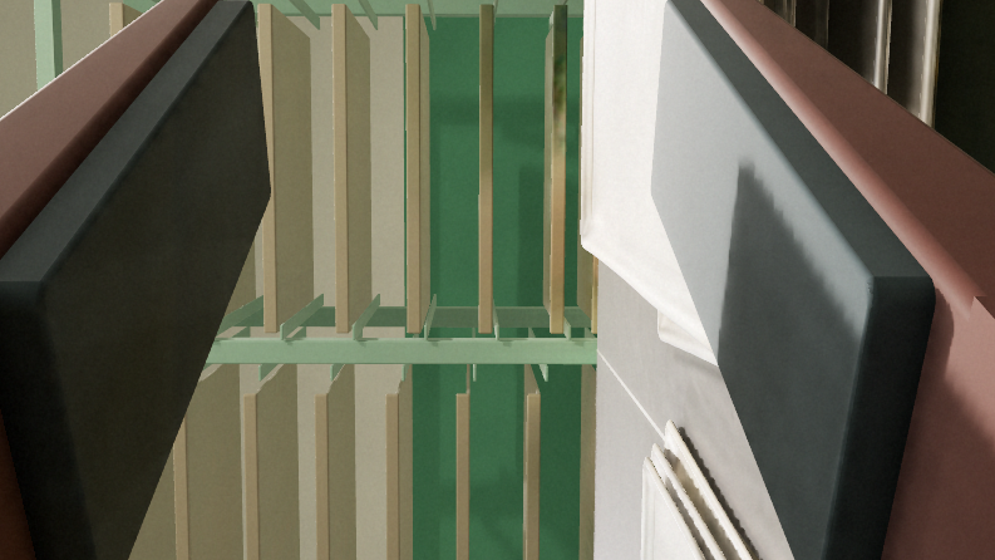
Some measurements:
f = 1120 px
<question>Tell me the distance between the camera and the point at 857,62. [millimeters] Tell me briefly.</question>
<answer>392 mm, roughly.</answer>
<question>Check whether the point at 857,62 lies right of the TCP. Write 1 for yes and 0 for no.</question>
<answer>1</answer>
